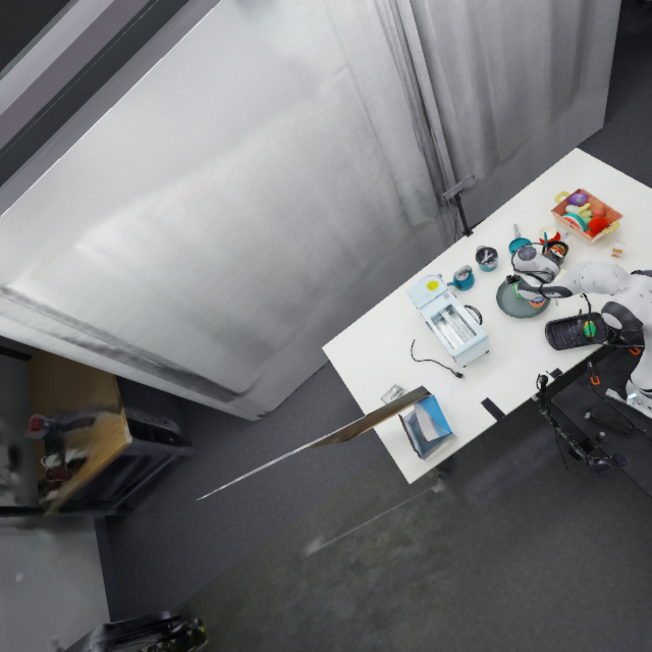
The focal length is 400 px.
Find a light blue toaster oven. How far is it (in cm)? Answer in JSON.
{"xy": [431, 306], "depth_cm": 204.1}
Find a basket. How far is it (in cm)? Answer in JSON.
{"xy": [617, 215], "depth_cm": 194.1}
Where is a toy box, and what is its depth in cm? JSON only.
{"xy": [428, 418], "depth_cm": 186.9}
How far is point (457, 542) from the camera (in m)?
2.452
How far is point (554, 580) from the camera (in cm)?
219.9
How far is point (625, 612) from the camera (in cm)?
203.8
